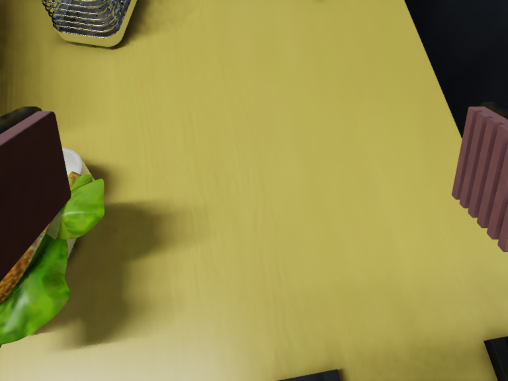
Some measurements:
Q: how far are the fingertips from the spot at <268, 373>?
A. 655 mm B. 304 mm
B

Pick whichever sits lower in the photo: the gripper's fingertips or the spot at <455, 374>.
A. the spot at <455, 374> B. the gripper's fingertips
A

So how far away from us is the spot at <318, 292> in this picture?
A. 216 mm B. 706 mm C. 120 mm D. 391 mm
D

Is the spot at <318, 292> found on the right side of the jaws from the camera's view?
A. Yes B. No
A

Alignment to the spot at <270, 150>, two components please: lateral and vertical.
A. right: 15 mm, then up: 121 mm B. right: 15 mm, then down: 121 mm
B

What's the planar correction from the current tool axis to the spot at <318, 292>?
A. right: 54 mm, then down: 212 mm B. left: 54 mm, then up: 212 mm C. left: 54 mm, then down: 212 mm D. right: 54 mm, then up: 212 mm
A

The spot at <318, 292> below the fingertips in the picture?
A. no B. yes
B

